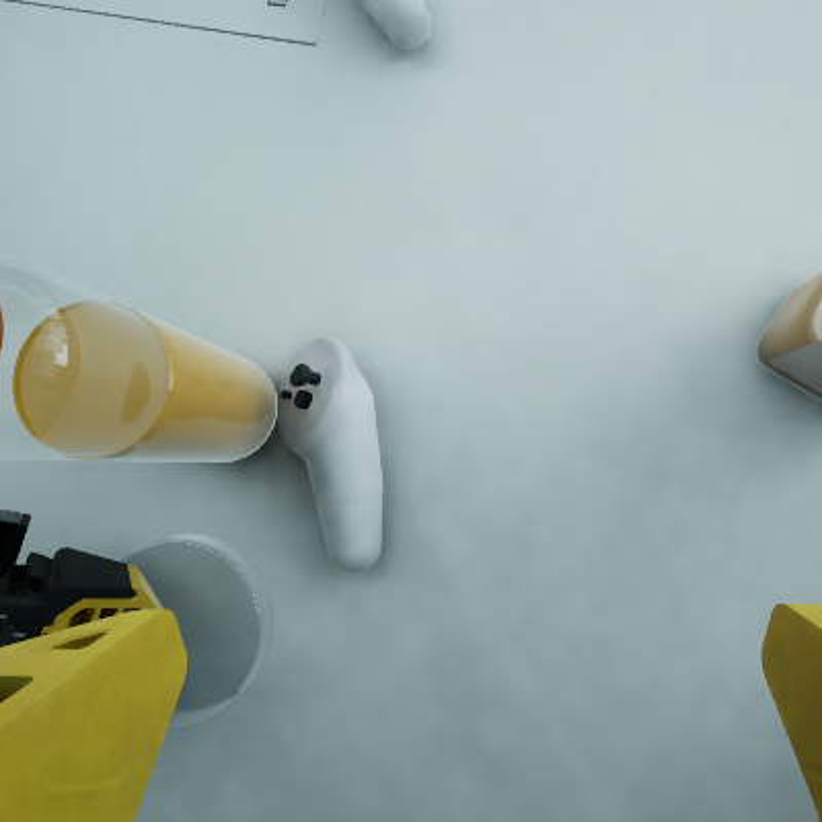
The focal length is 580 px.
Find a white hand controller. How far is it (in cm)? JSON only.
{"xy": [335, 416], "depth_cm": 30.0}
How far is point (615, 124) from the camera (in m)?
0.361
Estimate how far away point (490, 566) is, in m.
0.339
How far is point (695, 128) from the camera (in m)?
0.358
